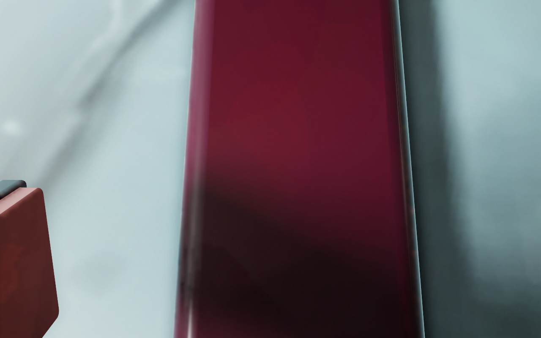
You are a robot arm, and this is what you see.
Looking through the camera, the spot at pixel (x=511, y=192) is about 11.7 centimetres away.
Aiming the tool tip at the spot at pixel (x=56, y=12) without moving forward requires 6.2 centimetres left and 3.4 centimetres up.
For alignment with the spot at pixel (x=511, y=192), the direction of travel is right.
